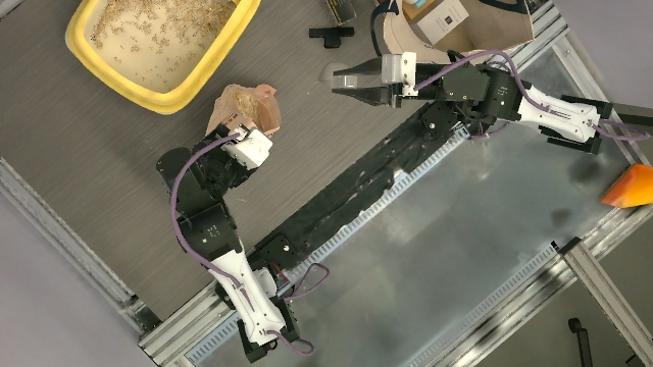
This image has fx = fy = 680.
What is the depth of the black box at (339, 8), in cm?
155.0
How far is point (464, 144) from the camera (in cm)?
160.2
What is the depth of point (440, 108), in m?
1.56
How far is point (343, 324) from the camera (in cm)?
162.3
